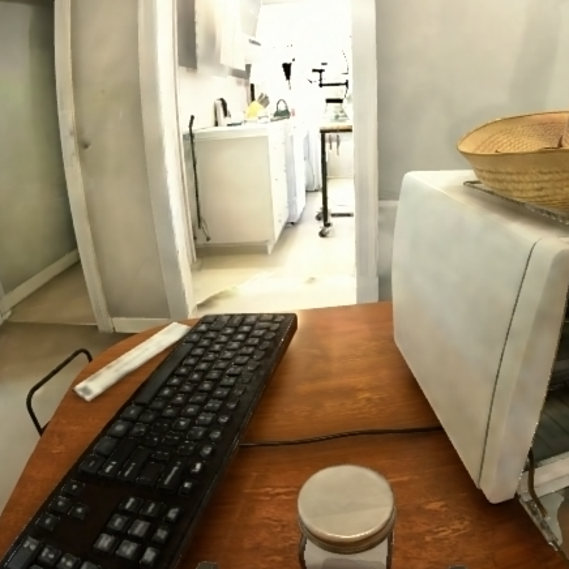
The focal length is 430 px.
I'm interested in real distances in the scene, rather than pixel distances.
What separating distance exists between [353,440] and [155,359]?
26.0 cm

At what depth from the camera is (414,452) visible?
12.82 inches

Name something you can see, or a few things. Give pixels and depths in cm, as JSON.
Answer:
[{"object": "wire rack", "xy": [547, 213], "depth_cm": 20.9}, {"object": "white strip", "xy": [174, 329], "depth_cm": 55.3}, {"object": "black keyboard", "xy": [152, 495], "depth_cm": 28.4}]

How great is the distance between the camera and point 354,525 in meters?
0.159

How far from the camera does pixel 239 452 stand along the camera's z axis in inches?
13.75

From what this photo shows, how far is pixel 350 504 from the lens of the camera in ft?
0.555

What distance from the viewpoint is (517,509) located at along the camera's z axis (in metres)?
0.250

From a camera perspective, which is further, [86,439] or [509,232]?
[86,439]

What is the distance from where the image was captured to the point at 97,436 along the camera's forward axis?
1.176ft

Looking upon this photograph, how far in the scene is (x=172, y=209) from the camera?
6.378 feet

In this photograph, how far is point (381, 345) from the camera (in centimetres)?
48.5

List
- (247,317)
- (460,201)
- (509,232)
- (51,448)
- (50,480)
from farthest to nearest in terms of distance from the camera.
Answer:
(247,317) > (51,448) > (50,480) > (460,201) > (509,232)

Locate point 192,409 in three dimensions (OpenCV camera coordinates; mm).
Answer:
(-85, 111, 374)

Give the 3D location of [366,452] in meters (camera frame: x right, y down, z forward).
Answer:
(0.064, 0.139, 0.334)

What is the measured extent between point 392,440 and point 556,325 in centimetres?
20.0

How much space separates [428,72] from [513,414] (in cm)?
170.2

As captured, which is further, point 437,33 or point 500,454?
point 437,33

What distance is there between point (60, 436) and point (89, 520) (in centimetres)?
13.6
